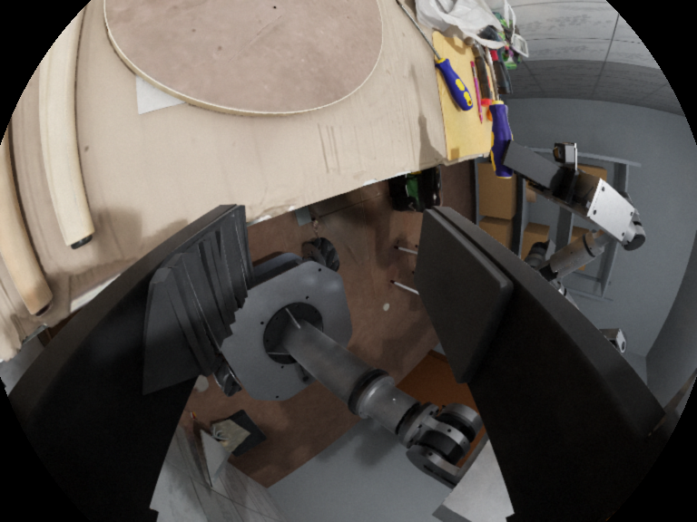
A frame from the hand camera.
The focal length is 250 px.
est. distance the white paper @ (x=152, y=102) to the white plastic bag @ (x=469, y=14): 49.9cm
est. distance the pale wooden leg @ (x=72, y=230) to the spot at pixel (x=301, y=122): 19.2cm
est. distance the spot at pixel (x=595, y=254) to the spot at pixel (x=257, y=468): 206.6cm
est. distance the spot at pixel (x=480, y=54) to the spot at pixel (x=377, y=304): 152.0cm
est. distance the spot at pixel (x=138, y=317) to the spot at pixel (x=499, y=75): 76.4cm
nearest pick (the white plastic bag @ (x=469, y=14), the pale wooden leg @ (x=72, y=230)): the pale wooden leg
extra depth of the spot at pixel (x=257, y=468) over the spot at pixel (x=499, y=75): 82.3cm
depth reading for the spot at pixel (x=480, y=54): 36.3cm
